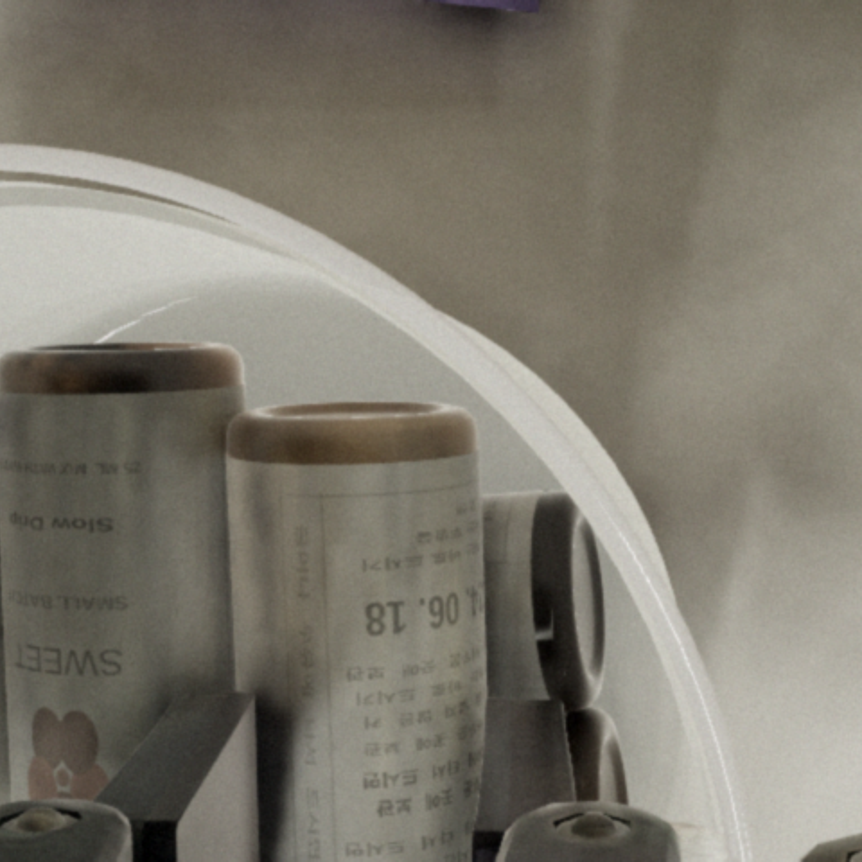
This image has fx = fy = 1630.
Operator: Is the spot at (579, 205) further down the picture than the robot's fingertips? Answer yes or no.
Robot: no
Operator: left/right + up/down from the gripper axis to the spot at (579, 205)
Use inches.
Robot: right by 0.8 inches, up by 2.2 inches
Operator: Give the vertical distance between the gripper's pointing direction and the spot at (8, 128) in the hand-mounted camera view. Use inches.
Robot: up by 2.6 inches
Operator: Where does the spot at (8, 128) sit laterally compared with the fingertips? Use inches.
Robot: left by 1.9 inches
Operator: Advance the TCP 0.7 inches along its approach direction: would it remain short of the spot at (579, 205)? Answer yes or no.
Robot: yes
